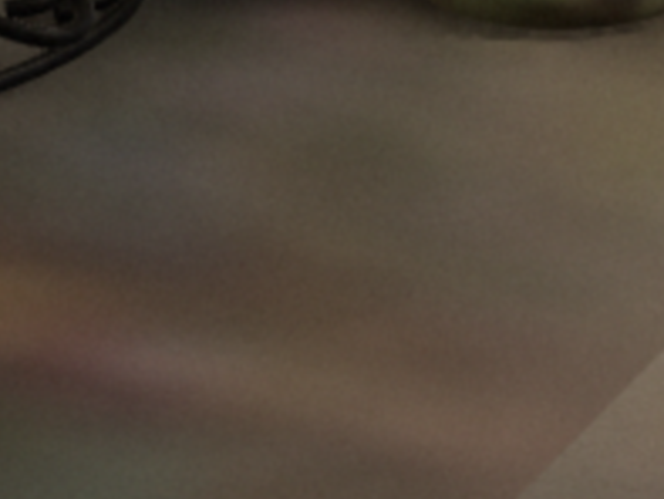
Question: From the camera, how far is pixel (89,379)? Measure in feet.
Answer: Roughly 10.4 feet

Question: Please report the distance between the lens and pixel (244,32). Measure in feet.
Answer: Roughly 11.1 feet

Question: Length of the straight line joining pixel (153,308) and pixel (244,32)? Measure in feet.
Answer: Roughly 0.8 feet

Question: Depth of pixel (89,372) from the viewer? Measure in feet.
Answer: Roughly 10.4 feet

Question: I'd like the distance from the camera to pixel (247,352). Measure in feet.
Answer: Roughly 10.4 feet

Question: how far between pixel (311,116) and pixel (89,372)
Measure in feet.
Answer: Roughly 0.7 feet

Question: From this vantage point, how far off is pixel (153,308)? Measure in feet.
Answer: Roughly 10.5 feet

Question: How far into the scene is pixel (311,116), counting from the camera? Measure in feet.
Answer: Roughly 10.9 feet

